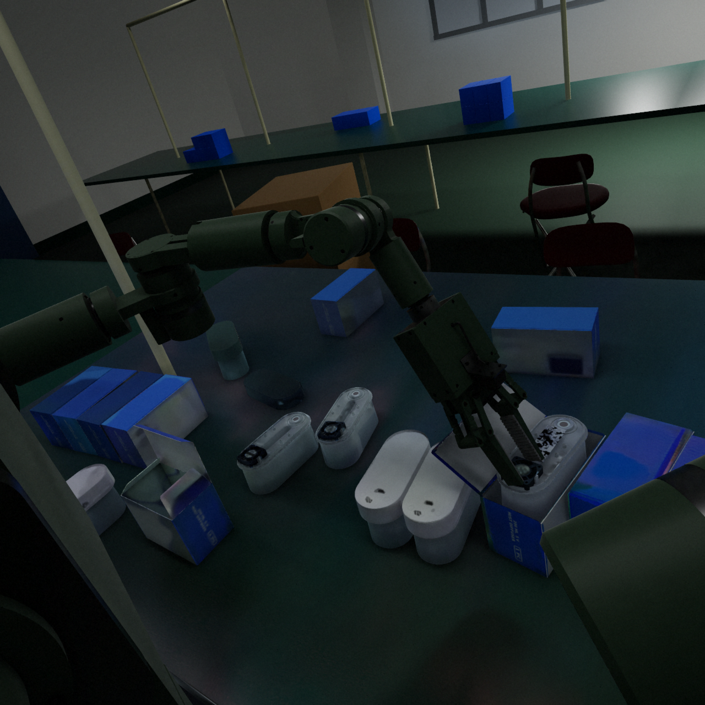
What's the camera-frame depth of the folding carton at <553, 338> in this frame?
The folding carton at <553, 338> appears at a camera distance of 1006 millimetres.
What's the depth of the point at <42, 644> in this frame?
The point at <42, 644> appears at a camera distance of 246 millimetres.
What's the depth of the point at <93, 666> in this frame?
The point at <93, 666> appears at a camera distance of 275 millimetres.
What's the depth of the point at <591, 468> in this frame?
The point at <591, 468> appears at a camera distance of 704 millimetres.
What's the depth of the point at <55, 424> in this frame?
The point at <55, 424> appears at a camera distance of 1211 millimetres.
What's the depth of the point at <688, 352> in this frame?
The point at <688, 352> appears at a camera distance of 1012 millimetres.
